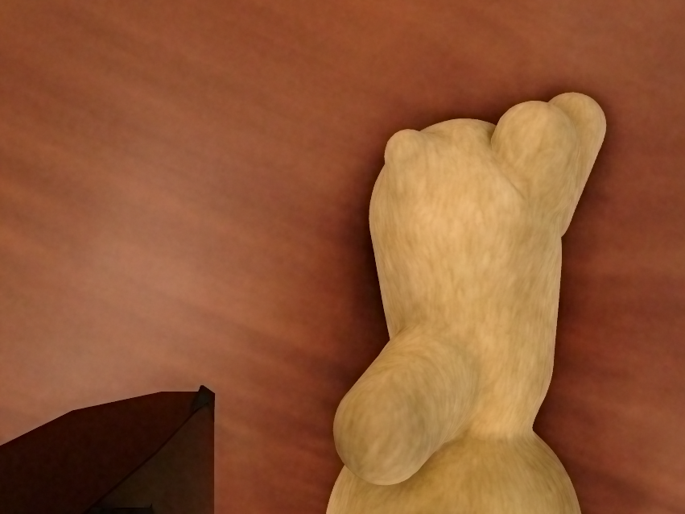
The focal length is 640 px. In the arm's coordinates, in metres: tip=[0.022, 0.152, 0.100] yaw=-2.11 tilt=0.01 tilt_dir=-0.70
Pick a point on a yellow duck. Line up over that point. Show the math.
Yellow duck: pixel (460, 320)
Where the gripper would land: (460, 443)
Offset right in the picture ≈ 0.001 m
Offset up in the picture ≈ 0.014 m
Picture right, in the arm's axes = (cos(yaw), sin(yaw)) = (cos(-2.11), sin(-2.11)) = (-0.513, -0.858)
Picture up, in the arm's axes = (-sin(yaw), cos(yaw)) = (0.858, -0.513)
Move = offset right * picture right + offset up * picture up = 0.001 * (-0.513, -0.858) + 0.014 * (0.858, -0.513) = (0.011, -0.008) m
Goal = tip + move = (0.022, 0.152) + (0.011, -0.008) = (0.033, 0.144) m
Distance to move = sqrt(0.011^2 + (-0.008)^2) = 0.014 m
Lined up to begin with (within 0.02 m)? 0.014 < 0.02, so yes
